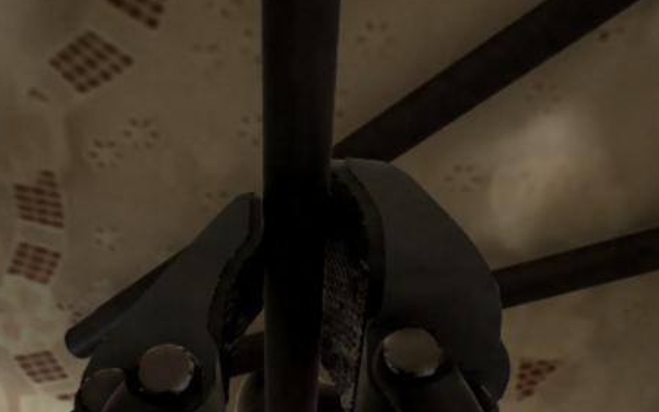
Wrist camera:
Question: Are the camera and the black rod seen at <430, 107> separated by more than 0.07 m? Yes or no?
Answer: Yes.

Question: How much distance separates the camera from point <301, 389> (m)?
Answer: 0.149

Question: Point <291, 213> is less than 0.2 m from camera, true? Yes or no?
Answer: Yes.

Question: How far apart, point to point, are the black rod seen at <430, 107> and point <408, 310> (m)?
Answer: 0.092

